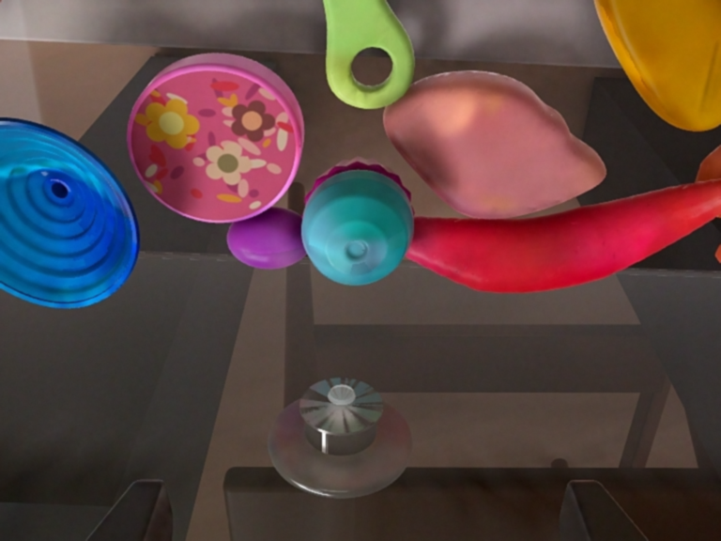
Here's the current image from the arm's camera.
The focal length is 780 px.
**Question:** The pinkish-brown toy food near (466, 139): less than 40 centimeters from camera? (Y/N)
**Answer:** Y

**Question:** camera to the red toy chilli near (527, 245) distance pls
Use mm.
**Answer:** 224 millimeters

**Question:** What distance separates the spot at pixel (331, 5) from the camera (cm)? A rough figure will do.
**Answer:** 20 centimeters

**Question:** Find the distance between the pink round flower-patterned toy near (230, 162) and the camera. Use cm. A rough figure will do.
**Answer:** 22 centimeters

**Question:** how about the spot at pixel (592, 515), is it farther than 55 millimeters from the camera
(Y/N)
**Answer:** Y

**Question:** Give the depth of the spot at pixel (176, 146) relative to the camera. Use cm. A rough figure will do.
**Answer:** 22 centimeters

